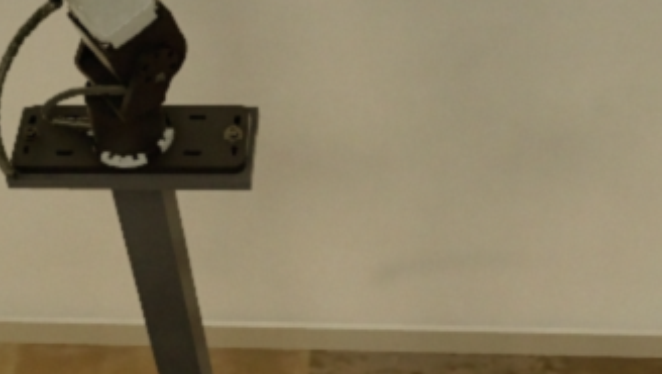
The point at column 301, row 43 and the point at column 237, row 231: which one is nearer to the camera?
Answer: the point at column 301, row 43
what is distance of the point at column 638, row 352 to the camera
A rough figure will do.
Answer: 2.1 metres
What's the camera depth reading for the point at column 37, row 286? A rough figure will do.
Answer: 2.0 metres
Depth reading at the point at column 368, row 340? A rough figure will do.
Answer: 2.1 metres
